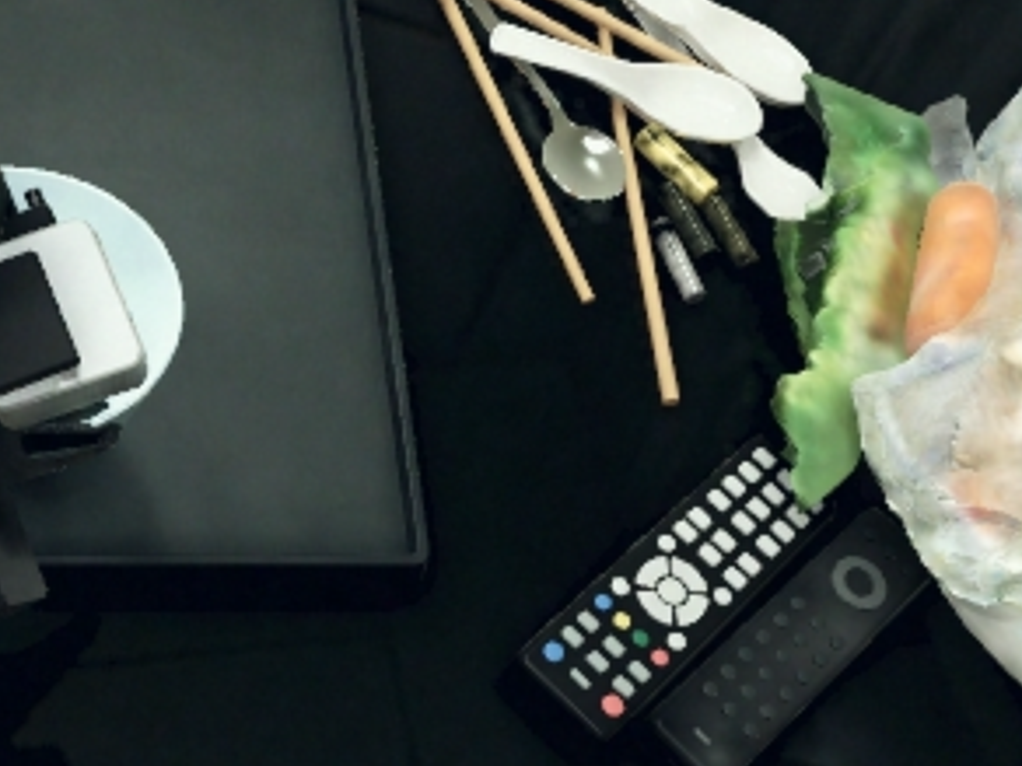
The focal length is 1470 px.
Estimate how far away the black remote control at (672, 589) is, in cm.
59.1
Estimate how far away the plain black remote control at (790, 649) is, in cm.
58.5
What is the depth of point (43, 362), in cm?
35.9
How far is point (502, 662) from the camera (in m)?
0.587
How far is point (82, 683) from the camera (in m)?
0.550
